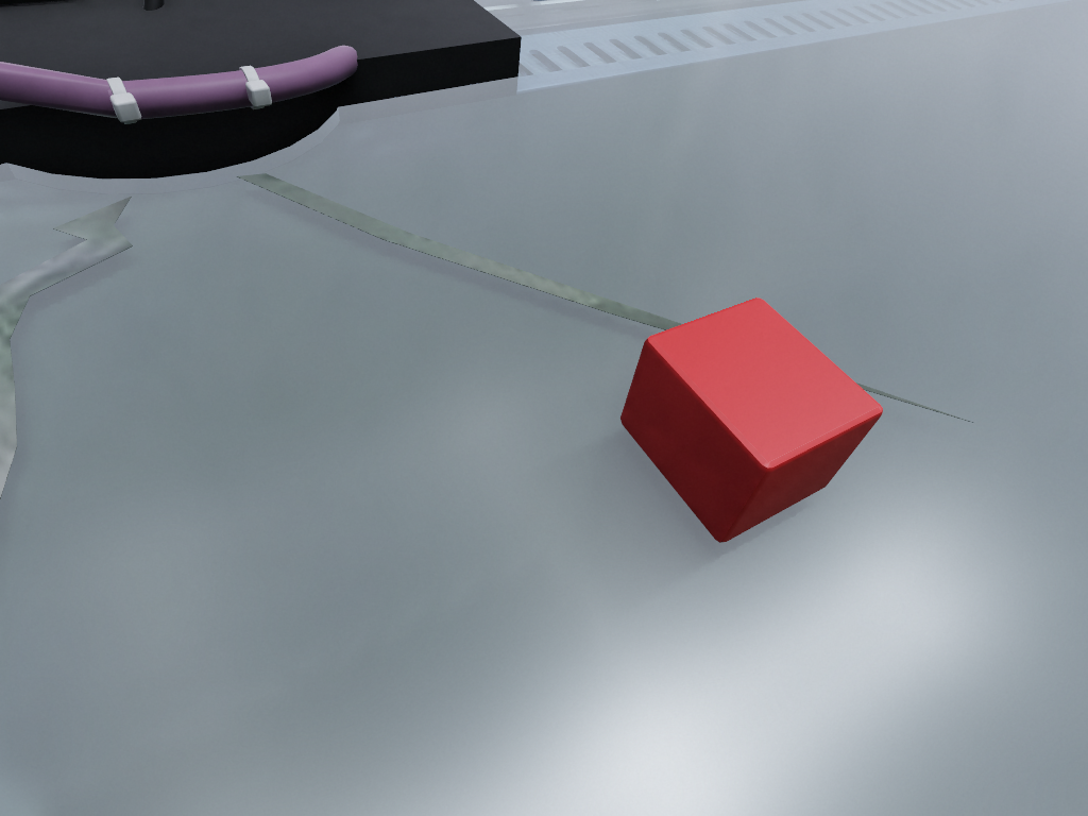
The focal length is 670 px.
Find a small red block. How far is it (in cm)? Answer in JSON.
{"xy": [706, 388], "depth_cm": 9.3}
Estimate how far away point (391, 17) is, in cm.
18.5
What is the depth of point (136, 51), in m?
0.156
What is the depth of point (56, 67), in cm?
14.7
